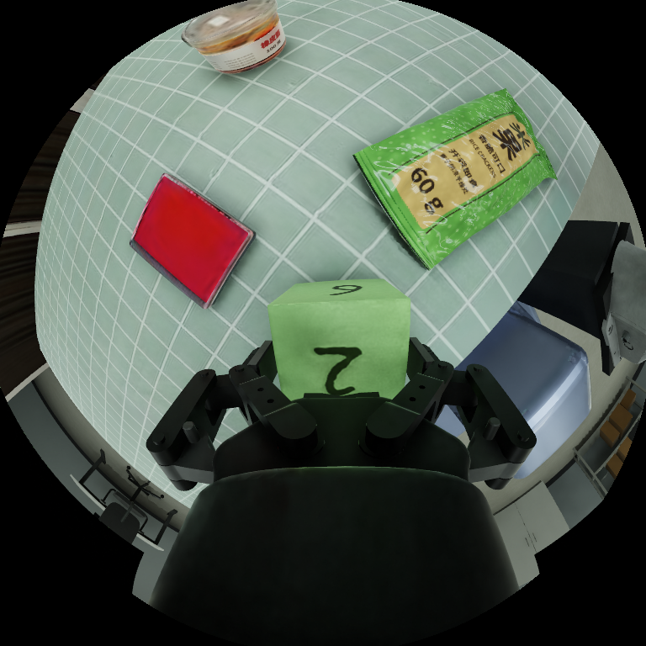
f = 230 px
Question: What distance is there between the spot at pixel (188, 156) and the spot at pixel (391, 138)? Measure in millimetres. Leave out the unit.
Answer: 177

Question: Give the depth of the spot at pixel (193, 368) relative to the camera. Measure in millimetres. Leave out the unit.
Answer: 214

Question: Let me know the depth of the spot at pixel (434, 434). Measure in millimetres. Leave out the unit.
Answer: 62

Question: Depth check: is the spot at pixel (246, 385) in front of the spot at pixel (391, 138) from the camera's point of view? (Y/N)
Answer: Y

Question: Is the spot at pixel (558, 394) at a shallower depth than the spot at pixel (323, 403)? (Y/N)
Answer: N

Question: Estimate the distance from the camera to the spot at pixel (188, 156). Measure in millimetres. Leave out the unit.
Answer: 145

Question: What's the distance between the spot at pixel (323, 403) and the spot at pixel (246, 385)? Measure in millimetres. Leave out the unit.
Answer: 31

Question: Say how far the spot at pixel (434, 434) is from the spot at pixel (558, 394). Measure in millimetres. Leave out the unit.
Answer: 291

